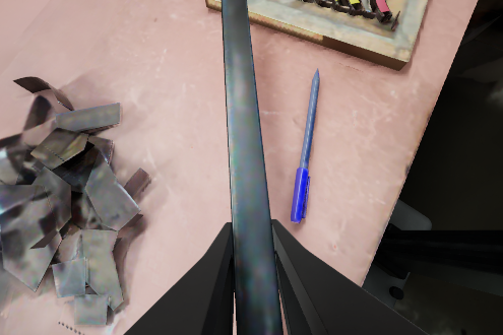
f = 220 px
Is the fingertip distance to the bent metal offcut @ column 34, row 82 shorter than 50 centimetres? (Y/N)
Y
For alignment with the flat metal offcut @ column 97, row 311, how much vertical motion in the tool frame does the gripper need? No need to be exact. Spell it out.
eight centimetres down
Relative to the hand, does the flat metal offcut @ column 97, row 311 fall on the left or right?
left
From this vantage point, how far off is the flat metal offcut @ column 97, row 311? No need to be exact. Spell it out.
sixteen centimetres
